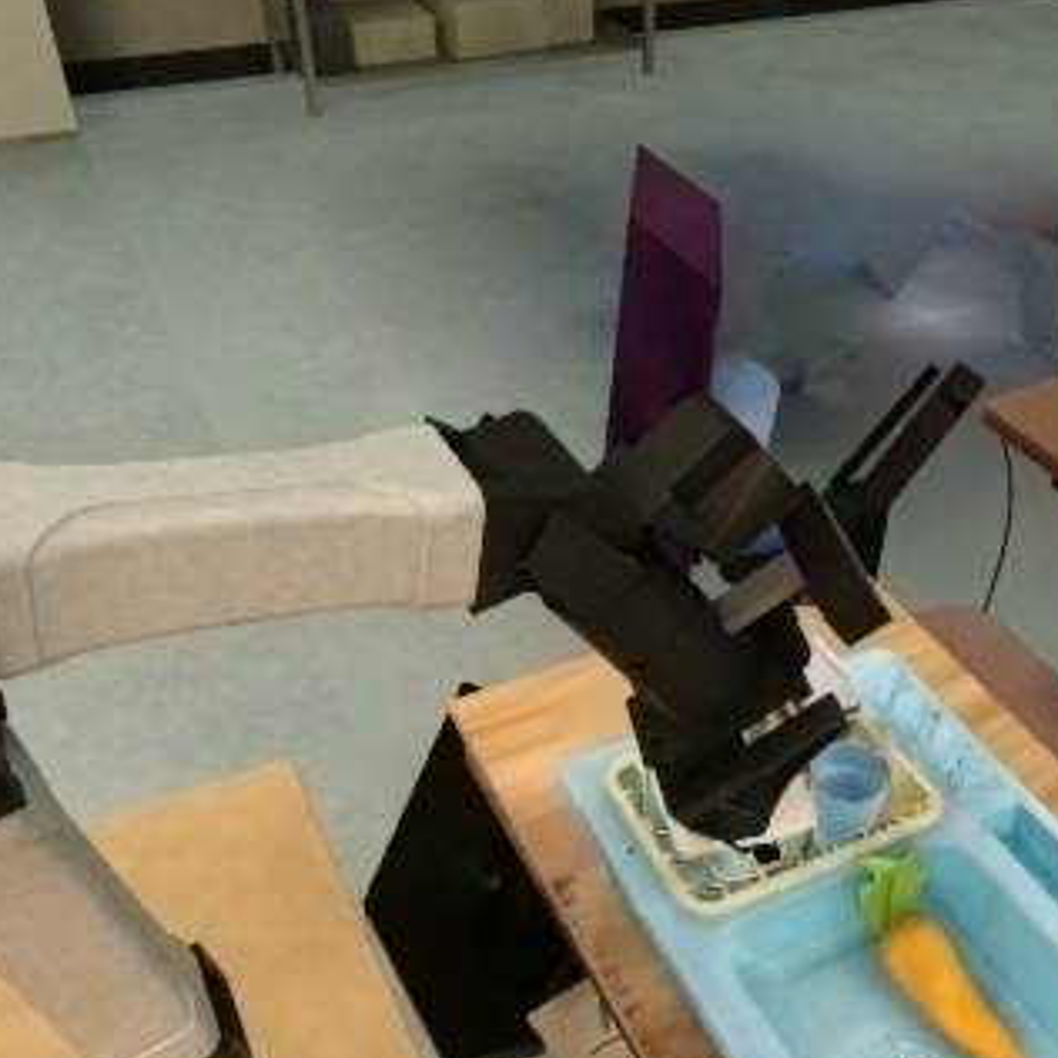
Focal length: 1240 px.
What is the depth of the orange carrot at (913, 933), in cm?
67.8
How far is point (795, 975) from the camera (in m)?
0.746
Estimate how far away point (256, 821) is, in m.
0.895
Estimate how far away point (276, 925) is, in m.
0.828
